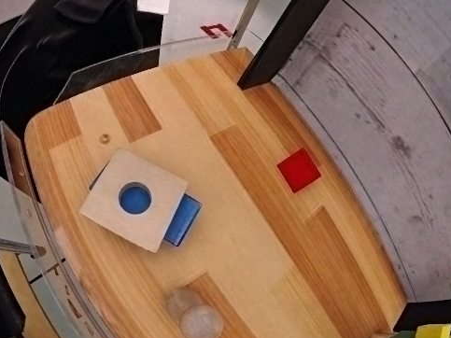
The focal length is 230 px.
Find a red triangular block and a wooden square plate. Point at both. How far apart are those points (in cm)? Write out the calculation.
Red triangular block: at (301, 176), depth ≈ 18.2 cm
Wooden square plate: at (157, 220), depth ≈ 11.2 cm
Offset across the image ≈ 10.6 cm
Depth offset = 18.2 - 11.2 = 7.0 cm
Distance = sqrt(offset across the image^2 + depth offset^2) = sqrt(10.6^2 + 7.0^2) = 12.7 cm
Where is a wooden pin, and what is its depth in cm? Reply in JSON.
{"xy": [207, 329], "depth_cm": 7.6}
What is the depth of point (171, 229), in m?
0.12
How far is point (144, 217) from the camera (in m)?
0.11
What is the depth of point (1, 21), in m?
0.24
